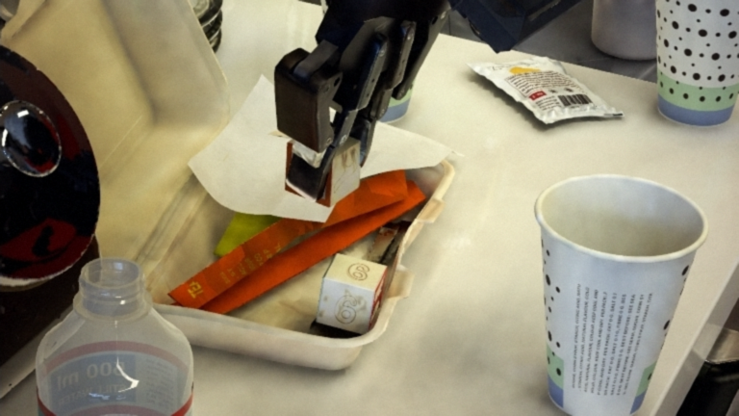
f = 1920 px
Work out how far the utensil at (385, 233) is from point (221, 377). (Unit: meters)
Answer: about 0.17 m
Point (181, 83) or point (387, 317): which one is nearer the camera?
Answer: point (387, 317)
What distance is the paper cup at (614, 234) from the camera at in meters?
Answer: about 1.04 m
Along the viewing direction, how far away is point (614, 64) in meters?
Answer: about 1.83 m
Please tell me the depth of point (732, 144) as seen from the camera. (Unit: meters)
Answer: about 1.33 m
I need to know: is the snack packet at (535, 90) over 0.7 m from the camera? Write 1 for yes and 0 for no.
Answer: 1
